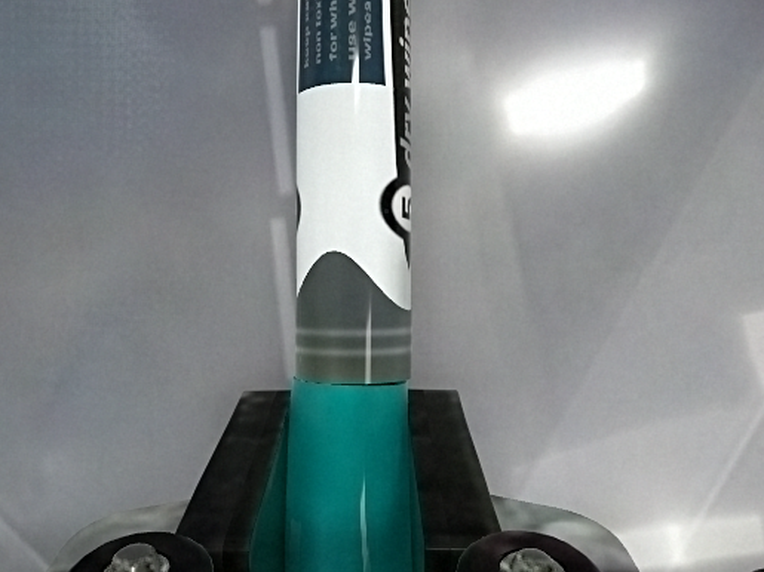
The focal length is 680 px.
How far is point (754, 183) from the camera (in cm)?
10.8
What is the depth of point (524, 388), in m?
0.11
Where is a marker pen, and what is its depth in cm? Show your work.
Pixel: (374, 180)
Edge pixels: (297, 94), (410, 94)
Span in the image = 410 − 297 = 113 px
Real span ≈ 1.5 cm
Depth = focal length × real span ÷ span in the image = 680 × 1.5 ÷ 113 = 9.0 cm
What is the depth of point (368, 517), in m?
0.08
